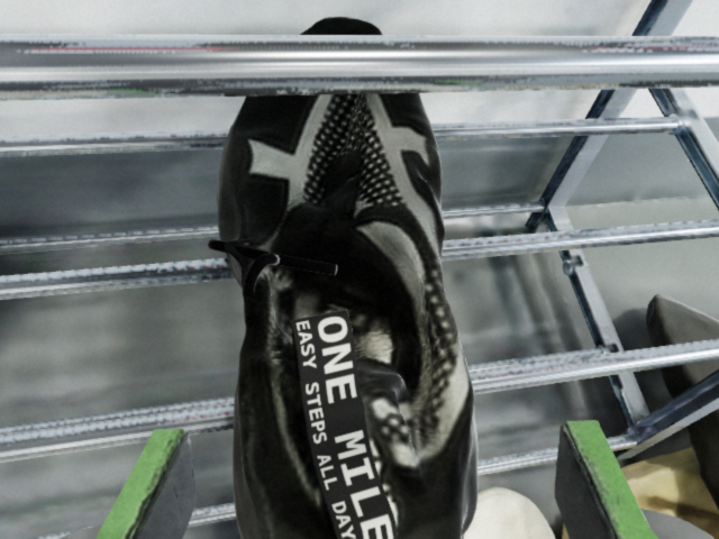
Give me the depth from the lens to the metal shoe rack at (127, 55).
0.089 m

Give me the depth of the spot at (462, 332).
0.480 m

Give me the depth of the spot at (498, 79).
0.101 m

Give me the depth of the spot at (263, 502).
0.180 m

